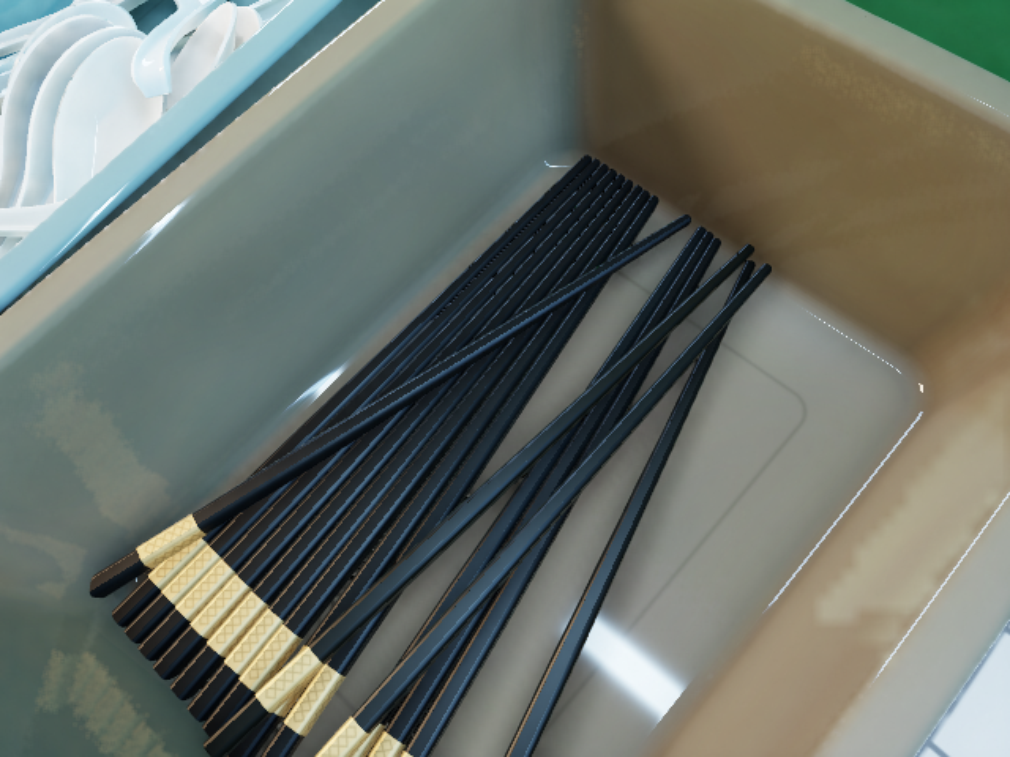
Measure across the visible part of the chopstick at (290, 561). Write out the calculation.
True size ≈ 12.7 cm
Edges: (177, 696), (438, 386)
Apparent size = √((438 - 177)² + (696 - 386)²) = 405 px
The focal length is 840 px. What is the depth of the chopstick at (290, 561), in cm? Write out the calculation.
Distance = focal length · true size / apparent size = 840 · 12.7 / 405 = 26.3 cm
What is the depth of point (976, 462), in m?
0.205
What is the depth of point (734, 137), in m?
0.278
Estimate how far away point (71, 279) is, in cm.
22.8
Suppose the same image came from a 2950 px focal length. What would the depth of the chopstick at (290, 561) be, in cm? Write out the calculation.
Distance = focal length · true size / apparent size = 2950 · 12.7 / 405 = 92.5 cm
